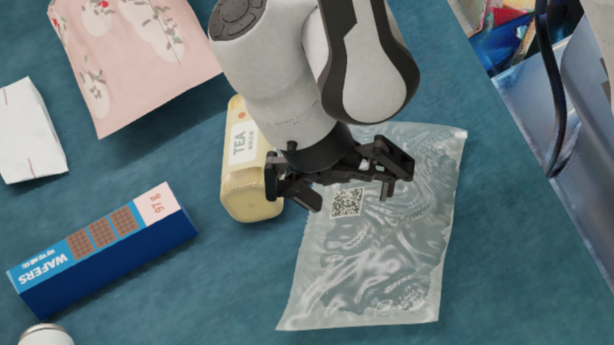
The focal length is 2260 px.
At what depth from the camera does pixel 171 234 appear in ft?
8.453

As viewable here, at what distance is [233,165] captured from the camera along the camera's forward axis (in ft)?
8.348

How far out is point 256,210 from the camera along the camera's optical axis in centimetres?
254.8

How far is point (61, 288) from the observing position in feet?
8.454

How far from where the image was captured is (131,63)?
2.698 metres

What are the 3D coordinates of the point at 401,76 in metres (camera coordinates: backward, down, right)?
(-2.185, -0.093, 0.091)

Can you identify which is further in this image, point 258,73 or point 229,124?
point 229,124

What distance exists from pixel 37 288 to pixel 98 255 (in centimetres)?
7.9

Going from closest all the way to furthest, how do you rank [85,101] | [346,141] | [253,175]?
1. [346,141]
2. [253,175]
3. [85,101]

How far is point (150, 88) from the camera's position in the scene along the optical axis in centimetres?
267.9

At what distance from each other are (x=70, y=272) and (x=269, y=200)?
263mm

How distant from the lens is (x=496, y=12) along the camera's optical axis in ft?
10.602

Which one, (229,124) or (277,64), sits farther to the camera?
(229,124)

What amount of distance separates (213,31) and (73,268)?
442 mm

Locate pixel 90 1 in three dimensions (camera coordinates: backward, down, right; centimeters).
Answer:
(-277.9, -21.0, -26.6)

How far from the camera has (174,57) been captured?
2.683m

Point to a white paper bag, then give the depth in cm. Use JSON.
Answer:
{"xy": [11, 110], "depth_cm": 280.5}

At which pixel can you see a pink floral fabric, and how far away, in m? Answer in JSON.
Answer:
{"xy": [140, 52], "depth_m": 2.698}

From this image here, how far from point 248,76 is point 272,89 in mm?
29
